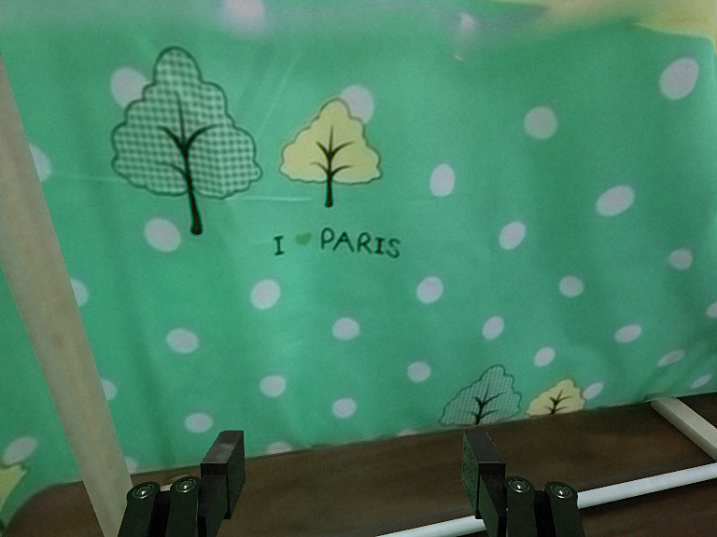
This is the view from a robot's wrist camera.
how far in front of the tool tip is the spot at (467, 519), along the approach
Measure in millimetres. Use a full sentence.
For the fingertips to be even with the spot at (467, 519), the arm must advance 208 millimetres.
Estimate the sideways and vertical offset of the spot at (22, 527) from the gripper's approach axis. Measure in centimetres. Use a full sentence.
Aligning the claw with the spot at (22, 527) in the gripper's own frame takes 31 centimetres to the left and 22 centimetres down.
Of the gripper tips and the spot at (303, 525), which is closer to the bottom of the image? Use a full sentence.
The spot at (303, 525) is closer to the bottom edge than the gripper tips.
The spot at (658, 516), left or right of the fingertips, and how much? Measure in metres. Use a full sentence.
With respect to the gripper tips, the lateral displacement of the spot at (658, 516) is 0.30 metres to the right.
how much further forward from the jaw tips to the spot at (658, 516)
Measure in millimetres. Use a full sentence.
Measured along the approach axis, the fingertips are short of the spot at (658, 516) by 240 millimetres.
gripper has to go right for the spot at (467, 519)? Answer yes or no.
yes
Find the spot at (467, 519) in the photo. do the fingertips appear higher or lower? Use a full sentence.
In the photo, the fingertips appear higher than the spot at (467, 519).
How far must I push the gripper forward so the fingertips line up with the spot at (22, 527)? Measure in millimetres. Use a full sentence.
Ignoring sideways offset, the spot at (22, 527) is ahead of the fingertips along the gripper's axis by 216 millimetres.
